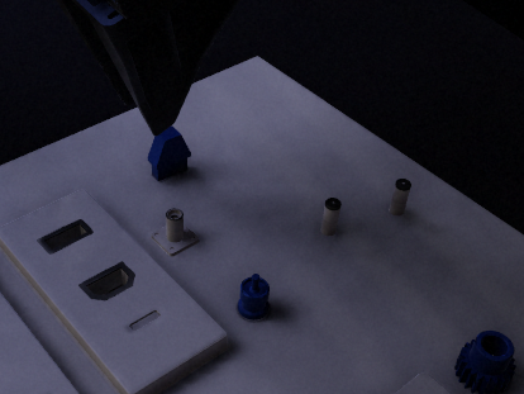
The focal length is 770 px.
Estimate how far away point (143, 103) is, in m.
0.340
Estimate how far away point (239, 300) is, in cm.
34.4
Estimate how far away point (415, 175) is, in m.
0.413
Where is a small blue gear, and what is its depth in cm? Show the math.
Pixel: (481, 373)
Edge pixels: (471, 392), (502, 334)
Apparent size = √((502 - 471)² + (392 - 334)²) = 66 px
Physical size ≈ 2.7 cm
Distance = focal length · physical size / apparent size = 770 · 2.7 / 66 = 31.5 cm
